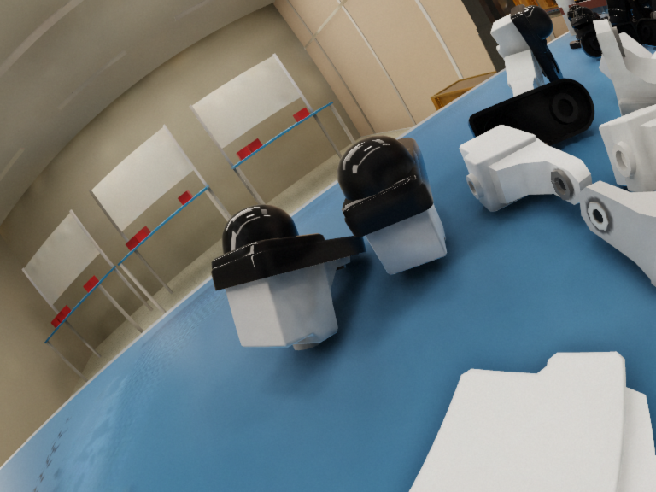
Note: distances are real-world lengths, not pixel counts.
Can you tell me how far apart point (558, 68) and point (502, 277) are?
0.16 meters

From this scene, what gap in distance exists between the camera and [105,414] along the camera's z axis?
11.7 centimetres

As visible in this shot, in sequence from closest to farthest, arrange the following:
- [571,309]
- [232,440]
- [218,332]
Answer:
[571,309] < [232,440] < [218,332]

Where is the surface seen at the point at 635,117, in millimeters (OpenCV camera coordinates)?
(66, -28, 37)

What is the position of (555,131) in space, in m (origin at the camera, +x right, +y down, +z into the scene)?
(0.087, -0.044, 0.088)

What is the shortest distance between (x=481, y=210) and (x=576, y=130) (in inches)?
2.22

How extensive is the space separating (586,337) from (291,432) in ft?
0.21

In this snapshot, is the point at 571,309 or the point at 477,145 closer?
the point at 571,309

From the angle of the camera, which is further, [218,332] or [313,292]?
[218,332]

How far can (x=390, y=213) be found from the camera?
69 millimetres

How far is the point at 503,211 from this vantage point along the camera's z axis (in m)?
0.08

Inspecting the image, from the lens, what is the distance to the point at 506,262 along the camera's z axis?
0.217ft

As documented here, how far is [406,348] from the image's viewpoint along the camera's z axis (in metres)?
0.07

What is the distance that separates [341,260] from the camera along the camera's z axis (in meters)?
0.10

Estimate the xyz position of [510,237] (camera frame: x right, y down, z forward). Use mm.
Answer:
(49, -2, 72)

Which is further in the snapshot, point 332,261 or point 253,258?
point 332,261

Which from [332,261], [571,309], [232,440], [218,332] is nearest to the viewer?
[571,309]

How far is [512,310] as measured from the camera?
2.17 inches

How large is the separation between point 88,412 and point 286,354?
0.16 meters

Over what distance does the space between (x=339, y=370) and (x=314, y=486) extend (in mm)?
30

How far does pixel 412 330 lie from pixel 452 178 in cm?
7.7

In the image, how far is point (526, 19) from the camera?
101 mm

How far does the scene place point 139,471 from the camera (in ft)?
0.23
